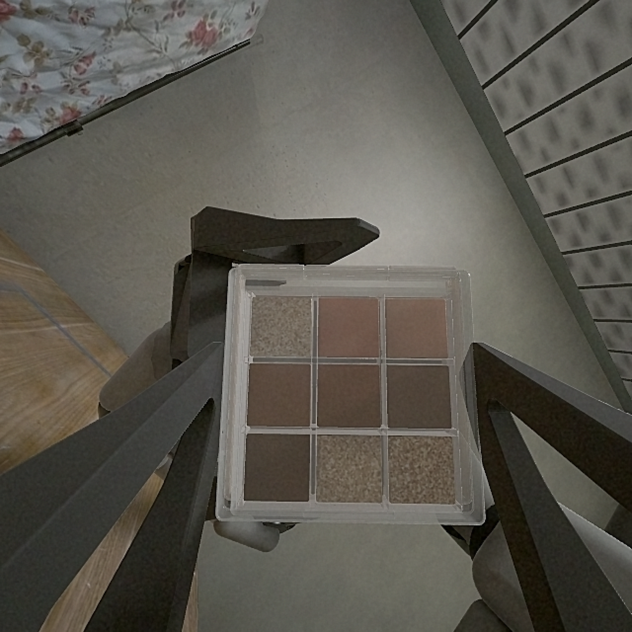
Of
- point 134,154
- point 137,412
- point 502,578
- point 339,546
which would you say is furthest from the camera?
point 339,546

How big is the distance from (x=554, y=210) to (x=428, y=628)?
1751 millimetres

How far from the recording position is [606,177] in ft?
3.523

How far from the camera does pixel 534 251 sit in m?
1.413

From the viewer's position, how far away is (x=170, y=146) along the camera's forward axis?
0.876 m

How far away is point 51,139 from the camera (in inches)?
29.51

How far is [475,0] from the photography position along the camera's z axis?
3.368 ft

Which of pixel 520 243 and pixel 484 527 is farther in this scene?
pixel 520 243

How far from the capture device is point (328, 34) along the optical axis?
104.9 cm

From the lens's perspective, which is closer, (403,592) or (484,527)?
(484,527)

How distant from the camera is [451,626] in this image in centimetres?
124.1

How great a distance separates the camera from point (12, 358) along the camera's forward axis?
1.292 feet

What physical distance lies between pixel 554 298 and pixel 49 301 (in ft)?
6.195

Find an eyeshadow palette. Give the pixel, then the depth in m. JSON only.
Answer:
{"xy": [383, 348], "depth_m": 0.084}

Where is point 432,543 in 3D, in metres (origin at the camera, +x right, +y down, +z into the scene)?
(0.457, 0.897, 1.206)

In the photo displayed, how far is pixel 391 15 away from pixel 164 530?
1612mm

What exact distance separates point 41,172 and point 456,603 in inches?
80.65

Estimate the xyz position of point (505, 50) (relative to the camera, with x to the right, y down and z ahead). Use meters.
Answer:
(0.652, -0.914, 1.055)
